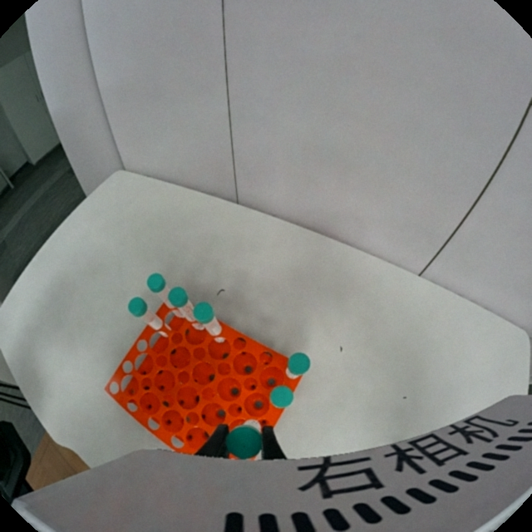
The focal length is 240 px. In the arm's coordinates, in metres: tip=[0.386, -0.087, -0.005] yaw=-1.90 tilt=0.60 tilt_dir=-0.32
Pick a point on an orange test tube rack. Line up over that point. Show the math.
Orange test tube rack: pixel (209, 391)
Going straight down, the gripper lands at: (254, 422)
Offset right in the picture ≈ -0.065 m
Offset up in the picture ≈ 0.034 m
Picture right, in the arm's axes = (cos(yaw), sin(yaw)) = (cos(-1.90), sin(-1.90)) = (-0.323, -0.946)
Picture up, in the arm's axes = (-sin(yaw), cos(yaw)) = (0.946, -0.323)
Move = offset right × picture right + offset up × picture up = -0.065 × (-0.323, -0.946) + 0.034 × (0.946, -0.323) = (0.053, 0.051) m
New position = tip + move = (0.386, -0.087) + (0.053, 0.051) = (0.439, -0.036) m
Distance to move = √(0.053² + 0.051²) = 0.074 m
Lined up already (within 0.02 m)? 0.074 ≥ 0.02, so no
